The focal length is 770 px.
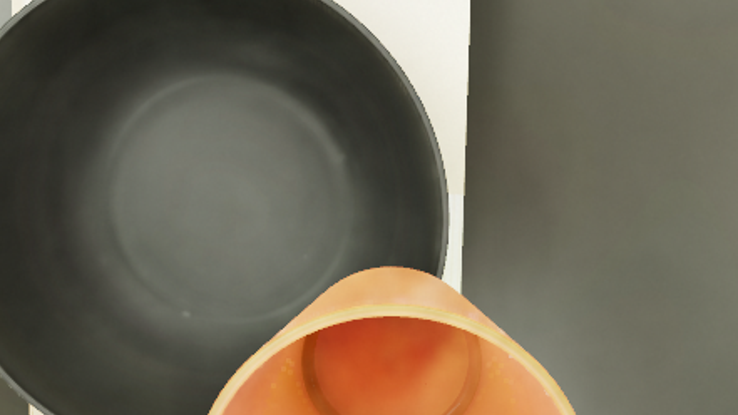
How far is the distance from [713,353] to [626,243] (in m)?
0.070

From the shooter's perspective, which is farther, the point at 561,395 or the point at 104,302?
the point at 104,302

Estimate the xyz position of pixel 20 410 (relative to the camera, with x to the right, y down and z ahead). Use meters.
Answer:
(-0.171, 0.100, 0.382)

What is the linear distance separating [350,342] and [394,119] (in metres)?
0.092

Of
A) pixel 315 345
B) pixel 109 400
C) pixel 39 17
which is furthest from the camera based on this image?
pixel 109 400

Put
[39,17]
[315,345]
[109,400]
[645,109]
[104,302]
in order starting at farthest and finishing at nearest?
[645,109]
[104,302]
[109,400]
[39,17]
[315,345]

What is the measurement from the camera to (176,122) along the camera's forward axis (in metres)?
0.312

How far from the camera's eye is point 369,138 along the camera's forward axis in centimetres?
30.0

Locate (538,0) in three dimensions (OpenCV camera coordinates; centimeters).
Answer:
(7.7, -9.4, 34.8)

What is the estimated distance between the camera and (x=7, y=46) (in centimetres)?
25.4

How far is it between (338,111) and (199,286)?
0.094m

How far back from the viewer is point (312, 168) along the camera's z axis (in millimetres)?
314

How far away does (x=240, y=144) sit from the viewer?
31.3 cm

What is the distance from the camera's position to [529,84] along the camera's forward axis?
1.160ft

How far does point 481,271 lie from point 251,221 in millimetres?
115

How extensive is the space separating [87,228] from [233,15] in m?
0.105

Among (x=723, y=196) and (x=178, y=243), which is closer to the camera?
(x=178, y=243)

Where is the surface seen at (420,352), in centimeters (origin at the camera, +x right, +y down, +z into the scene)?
(1.5, 4.2, 22.4)

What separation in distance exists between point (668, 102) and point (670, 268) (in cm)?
7.8

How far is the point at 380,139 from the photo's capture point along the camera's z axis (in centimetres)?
29.5

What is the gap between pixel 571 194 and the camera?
1.182 ft

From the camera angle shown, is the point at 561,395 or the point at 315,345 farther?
the point at 315,345

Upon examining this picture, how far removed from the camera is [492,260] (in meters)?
0.366
